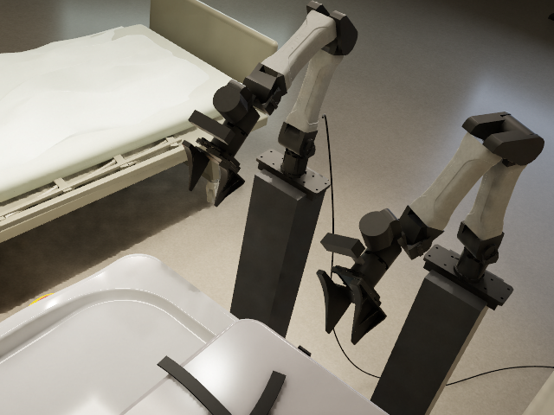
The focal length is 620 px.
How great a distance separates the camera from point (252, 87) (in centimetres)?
126.7

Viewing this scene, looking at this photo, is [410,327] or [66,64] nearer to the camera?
[410,327]

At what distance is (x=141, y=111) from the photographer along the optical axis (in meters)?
2.47

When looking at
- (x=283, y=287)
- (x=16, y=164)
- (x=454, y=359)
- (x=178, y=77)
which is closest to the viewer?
(x=454, y=359)

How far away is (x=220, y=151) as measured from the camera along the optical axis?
4.009 feet

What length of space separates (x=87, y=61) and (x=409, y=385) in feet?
6.01

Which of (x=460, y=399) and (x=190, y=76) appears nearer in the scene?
(x=460, y=399)

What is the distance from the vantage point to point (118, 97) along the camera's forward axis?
8.058ft

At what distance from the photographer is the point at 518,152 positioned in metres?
1.12

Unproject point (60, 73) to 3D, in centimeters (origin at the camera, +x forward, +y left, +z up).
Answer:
(247.1, 85.9, 53.4)

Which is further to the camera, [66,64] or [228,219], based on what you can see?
[228,219]

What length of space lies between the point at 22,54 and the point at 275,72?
1752 millimetres

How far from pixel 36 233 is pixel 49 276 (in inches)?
10.24

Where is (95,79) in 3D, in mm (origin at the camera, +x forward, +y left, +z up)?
(2545, 740, 525)

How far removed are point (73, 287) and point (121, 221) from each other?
5.324 feet

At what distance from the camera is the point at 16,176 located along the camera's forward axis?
207.7 cm

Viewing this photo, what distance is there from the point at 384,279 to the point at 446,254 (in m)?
1.33

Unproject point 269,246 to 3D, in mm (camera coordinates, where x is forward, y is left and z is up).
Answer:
(1683, 20, -106)

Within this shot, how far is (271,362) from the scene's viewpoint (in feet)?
2.94

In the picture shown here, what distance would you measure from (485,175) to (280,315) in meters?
0.86

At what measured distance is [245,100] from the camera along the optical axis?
1.22 metres

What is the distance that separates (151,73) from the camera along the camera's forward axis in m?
2.69

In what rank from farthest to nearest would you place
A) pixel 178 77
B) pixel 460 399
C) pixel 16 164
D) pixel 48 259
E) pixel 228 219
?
pixel 228 219 > pixel 178 77 > pixel 48 259 > pixel 460 399 > pixel 16 164
